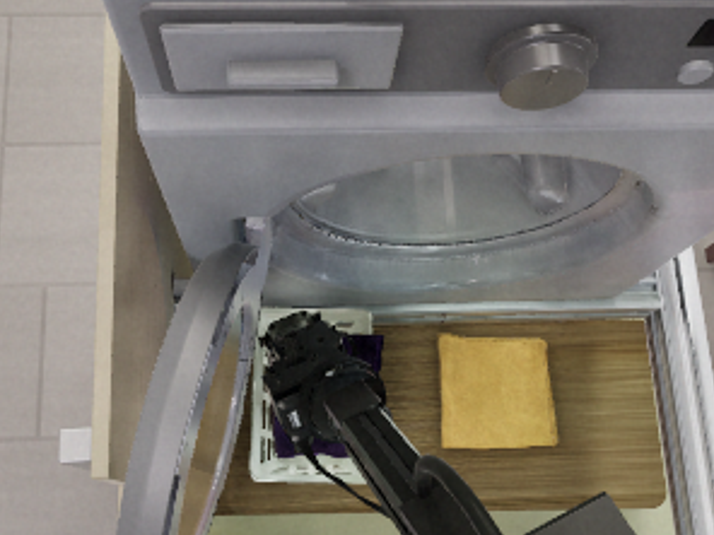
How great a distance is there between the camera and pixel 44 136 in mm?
1720

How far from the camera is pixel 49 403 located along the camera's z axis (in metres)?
1.557

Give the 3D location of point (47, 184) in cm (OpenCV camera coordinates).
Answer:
(-64.1, -16.7, 168.9)

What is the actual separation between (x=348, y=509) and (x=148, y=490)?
347mm

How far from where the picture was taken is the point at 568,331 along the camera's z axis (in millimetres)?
773

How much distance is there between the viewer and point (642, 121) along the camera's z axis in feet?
1.372

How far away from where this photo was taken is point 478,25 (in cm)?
35.1

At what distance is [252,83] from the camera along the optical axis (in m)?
0.356

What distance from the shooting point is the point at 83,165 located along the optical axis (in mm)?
1708

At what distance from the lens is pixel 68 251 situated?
1.650 metres

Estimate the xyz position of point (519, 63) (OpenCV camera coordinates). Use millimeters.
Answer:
(68, -85, 356)
